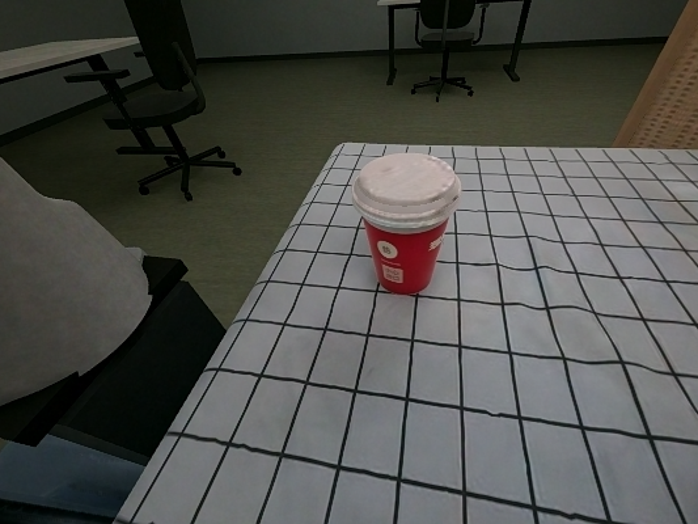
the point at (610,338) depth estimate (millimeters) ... 205
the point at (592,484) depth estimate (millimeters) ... 154
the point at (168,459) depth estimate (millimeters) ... 203
